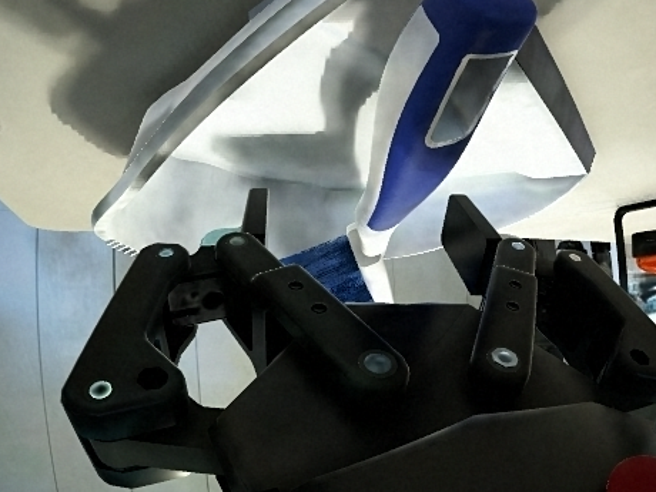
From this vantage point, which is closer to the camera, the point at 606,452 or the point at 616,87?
the point at 606,452

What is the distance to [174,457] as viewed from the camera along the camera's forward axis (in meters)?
0.073

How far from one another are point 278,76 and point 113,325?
0.326 ft

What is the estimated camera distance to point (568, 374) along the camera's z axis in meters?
0.085

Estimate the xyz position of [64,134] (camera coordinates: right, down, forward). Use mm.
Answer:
(-118, -52, 175)

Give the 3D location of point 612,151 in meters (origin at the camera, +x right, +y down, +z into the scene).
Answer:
(0.179, -0.060, 0.240)

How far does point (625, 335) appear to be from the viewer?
9.3cm

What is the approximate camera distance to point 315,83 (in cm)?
15.2

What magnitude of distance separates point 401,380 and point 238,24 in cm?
10.4

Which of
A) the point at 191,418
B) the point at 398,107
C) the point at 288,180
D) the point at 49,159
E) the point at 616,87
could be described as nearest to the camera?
the point at 191,418

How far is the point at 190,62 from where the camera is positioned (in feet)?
0.440

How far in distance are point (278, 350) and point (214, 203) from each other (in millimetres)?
156

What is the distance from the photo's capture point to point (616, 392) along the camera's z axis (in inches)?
3.44

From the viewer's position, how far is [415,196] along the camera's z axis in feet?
0.443

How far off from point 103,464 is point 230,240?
0.065 meters

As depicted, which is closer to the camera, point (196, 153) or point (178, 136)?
point (178, 136)

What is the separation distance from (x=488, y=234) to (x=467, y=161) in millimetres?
129

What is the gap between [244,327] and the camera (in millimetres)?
122

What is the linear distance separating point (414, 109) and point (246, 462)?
78 mm

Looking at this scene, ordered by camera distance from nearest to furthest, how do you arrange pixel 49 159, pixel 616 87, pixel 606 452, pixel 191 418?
1. pixel 606 452
2. pixel 191 418
3. pixel 616 87
4. pixel 49 159

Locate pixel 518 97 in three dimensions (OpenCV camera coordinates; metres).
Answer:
(0.067, -0.052, 0.143)

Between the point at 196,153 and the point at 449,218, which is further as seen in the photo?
the point at 196,153

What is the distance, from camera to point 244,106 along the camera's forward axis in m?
0.167
